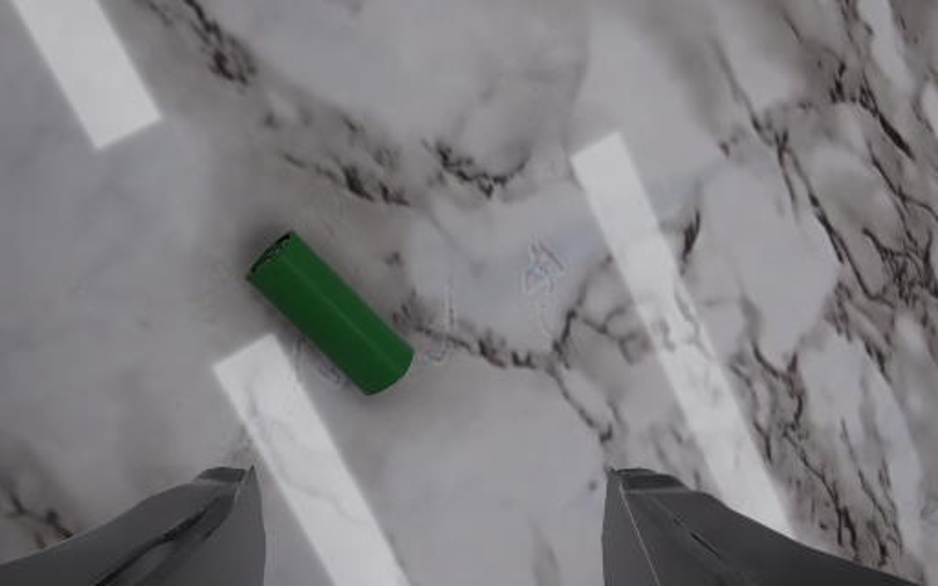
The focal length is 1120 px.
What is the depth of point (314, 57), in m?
0.20
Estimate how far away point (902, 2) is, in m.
0.25
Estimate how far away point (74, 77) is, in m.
0.18
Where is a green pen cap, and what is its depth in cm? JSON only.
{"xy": [295, 297], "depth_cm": 18.9}
